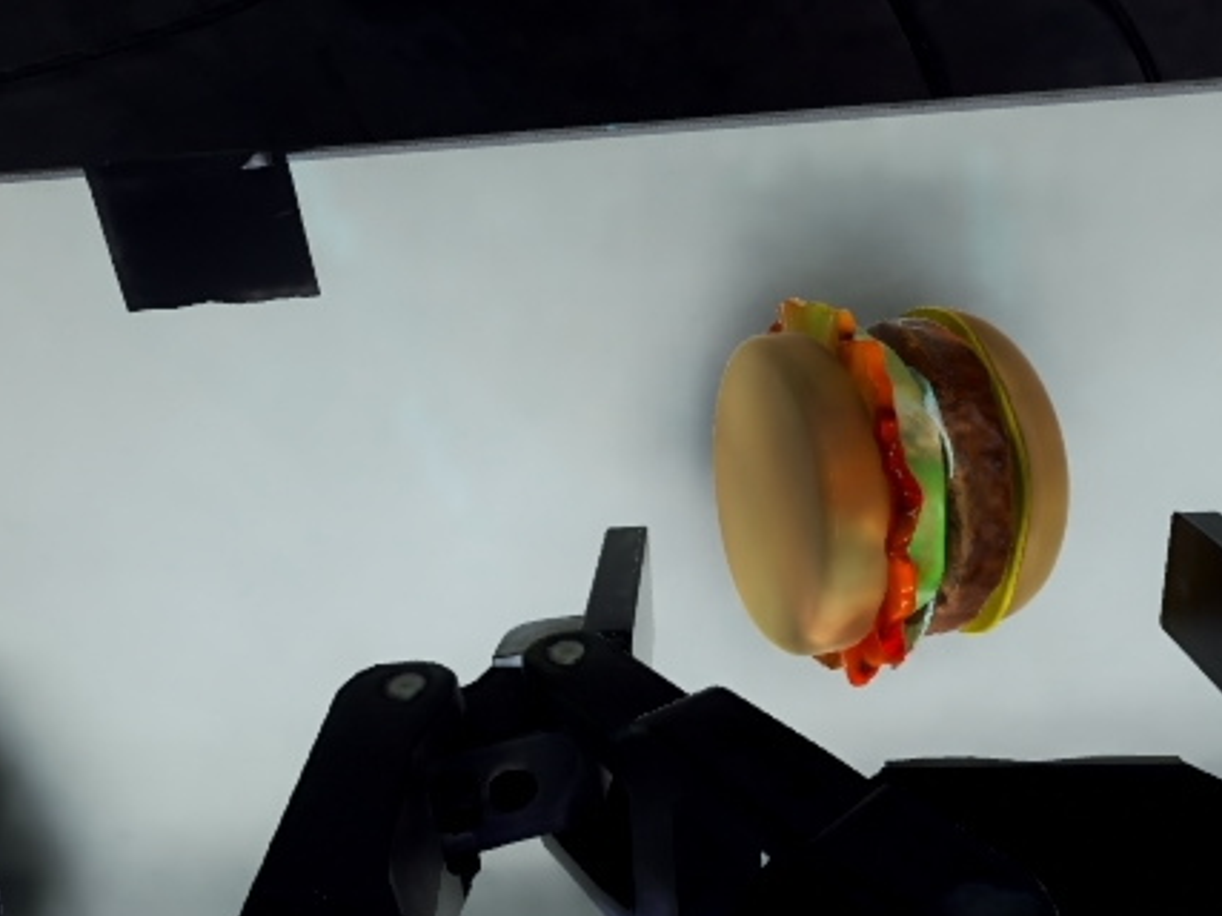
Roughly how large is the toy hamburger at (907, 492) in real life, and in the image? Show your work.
True size ≈ 7.6 cm
Endpoints: (716, 492), (1070, 492)
Size in pixels = 1070 - 716 = 354 px
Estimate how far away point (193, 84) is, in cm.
94.9
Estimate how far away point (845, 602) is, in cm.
16.4
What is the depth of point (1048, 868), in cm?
8.1
